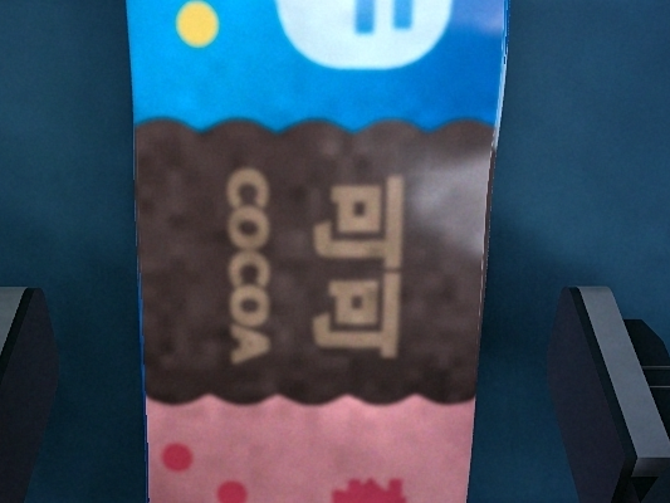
Q1. How far into the scene is the point at (40, 84), counting from the camera? Answer in centimeters.
A1. 17.4 cm

Q2. How far into the scene is the point at (264, 106), counting from the camera? Answer in centimeters.
A2. 12.7 cm

Q3. How far into the scene is the point at (81, 404), counting from the camera? Answer in centimeters.
A3. 19.6 cm

Q4. How far into the scene is the point at (311, 431), counting from the camera? Answer in centimeters.
A4. 14.4 cm

Q5. How far into the scene is the point at (229, 322), counting from the camera? Answer in centimeters.
A5. 13.8 cm

Q6. How far into the scene is the point at (145, 121), counting from the camera? Answer in centimeters.
A6. 12.8 cm

